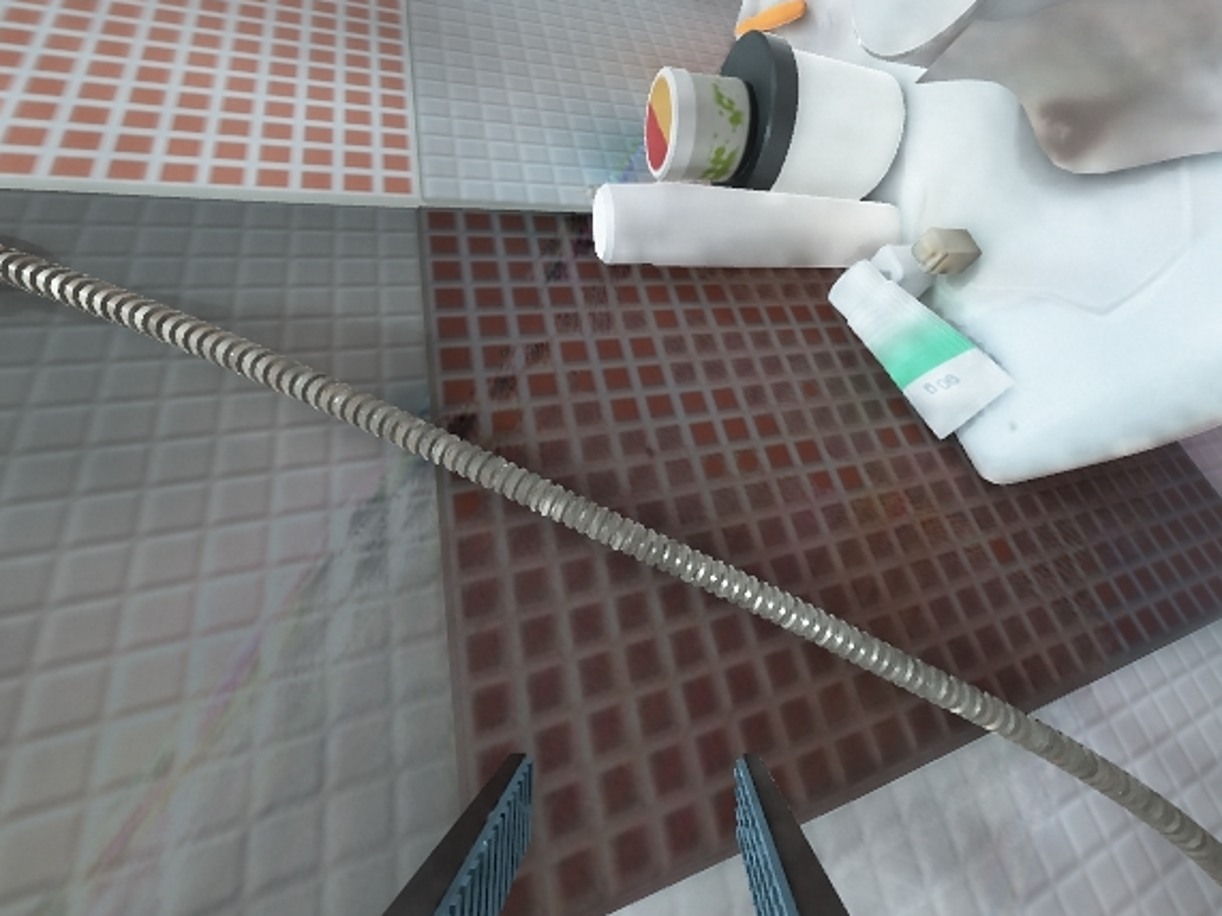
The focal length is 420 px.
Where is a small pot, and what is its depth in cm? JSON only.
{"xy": [692, 127], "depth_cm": 25.0}
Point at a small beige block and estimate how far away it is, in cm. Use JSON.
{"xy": [938, 260], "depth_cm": 25.4}
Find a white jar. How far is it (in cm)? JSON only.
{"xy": [829, 133], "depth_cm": 27.5}
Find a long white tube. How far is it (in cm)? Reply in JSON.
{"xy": [670, 234], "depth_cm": 24.8}
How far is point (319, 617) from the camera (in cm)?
17.1
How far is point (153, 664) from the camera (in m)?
0.15
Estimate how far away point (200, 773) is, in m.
0.14
